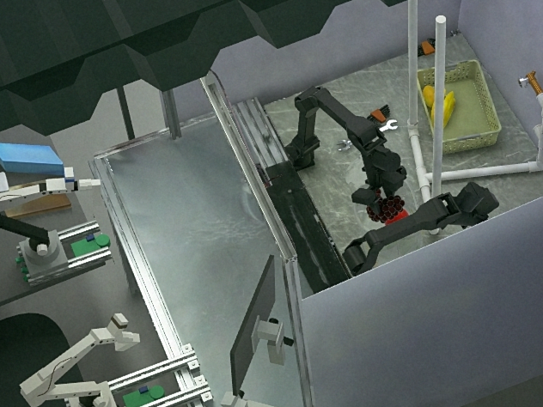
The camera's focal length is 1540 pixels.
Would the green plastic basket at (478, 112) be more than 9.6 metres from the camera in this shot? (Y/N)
N
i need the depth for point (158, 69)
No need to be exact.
approximately 2.5 metres
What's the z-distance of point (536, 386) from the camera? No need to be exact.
approximately 5.1 metres
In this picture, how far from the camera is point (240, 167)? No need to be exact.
approximately 3.7 metres
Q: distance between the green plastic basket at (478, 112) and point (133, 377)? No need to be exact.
approximately 1.4 metres
